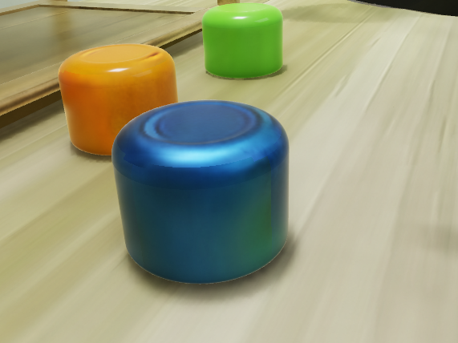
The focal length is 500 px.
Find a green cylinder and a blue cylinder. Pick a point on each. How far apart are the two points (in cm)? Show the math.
Green cylinder: pixel (249, 62), depth ≈ 30.6 cm
Blue cylinder: pixel (215, 220), depth ≈ 12.9 cm
Offset across the image ≈ 7.4 cm
Depth offset = 30.6 − 12.9 = 17.7 cm
Straight-line distance = √(offset across the image² + depth offset²) = √(7.4² + 17.7²) = 19.2 cm
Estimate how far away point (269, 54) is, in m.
0.309
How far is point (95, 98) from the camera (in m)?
0.205
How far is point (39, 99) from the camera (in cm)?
25.8
